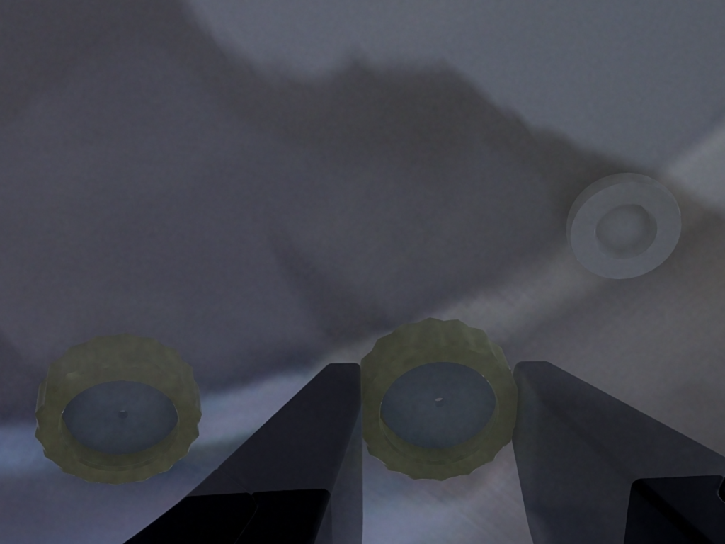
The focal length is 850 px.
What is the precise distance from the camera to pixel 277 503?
67 mm

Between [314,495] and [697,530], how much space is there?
29mm

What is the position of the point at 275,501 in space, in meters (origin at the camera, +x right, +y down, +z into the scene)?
(-0.007, 0.018, 0.068)

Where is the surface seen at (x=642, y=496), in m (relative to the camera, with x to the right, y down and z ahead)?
(0.023, 0.019, 0.070)

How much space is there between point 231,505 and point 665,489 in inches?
1.39

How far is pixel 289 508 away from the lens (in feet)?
0.219

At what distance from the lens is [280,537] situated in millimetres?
62

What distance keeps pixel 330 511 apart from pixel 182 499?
1.2 centimetres

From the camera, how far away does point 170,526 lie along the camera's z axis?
6.4 centimetres

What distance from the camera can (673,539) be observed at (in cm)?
6.5

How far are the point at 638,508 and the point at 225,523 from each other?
3.4cm

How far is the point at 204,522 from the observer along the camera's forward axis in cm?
6.5

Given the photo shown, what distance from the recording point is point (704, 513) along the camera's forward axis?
0.214ft

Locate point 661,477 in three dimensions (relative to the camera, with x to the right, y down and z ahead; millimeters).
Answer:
(25, 17, 72)

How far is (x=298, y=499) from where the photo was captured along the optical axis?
68 mm

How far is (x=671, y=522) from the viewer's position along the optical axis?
65 millimetres
